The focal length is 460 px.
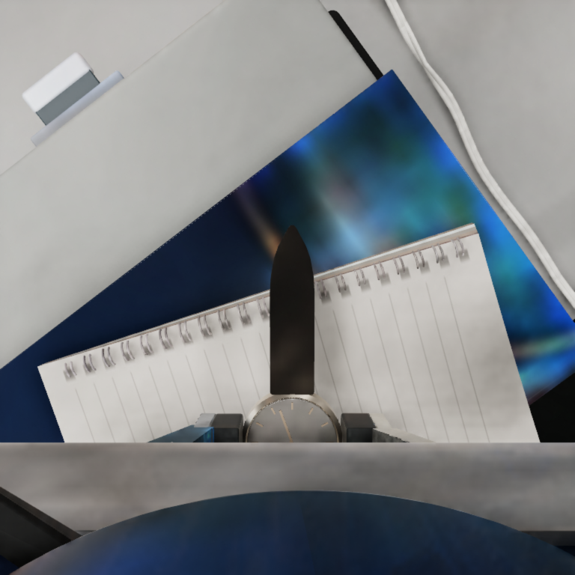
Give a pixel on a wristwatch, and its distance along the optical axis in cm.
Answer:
(299, 406), 15.4 cm

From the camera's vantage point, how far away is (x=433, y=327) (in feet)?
0.625

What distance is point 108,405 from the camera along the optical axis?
0.191 m

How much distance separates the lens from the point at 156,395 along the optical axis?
0.191 m

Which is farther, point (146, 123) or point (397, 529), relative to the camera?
point (146, 123)

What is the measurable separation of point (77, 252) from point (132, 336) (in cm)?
6.1

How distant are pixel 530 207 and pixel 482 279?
0.628ft

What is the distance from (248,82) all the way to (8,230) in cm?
13.6

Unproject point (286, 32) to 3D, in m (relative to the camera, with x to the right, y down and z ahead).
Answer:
(-0.001, -0.121, 0.216)

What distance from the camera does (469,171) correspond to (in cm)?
33.9

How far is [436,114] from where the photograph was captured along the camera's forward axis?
0.337m

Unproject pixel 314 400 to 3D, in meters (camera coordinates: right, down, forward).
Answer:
(0.009, 0.038, 0.154)

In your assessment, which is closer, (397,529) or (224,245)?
(397,529)

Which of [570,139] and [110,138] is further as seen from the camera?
[570,139]

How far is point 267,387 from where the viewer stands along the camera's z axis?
19.2cm

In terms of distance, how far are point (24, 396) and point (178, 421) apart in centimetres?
6.9

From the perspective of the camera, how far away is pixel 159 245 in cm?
22.1

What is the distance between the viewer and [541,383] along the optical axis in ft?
0.653
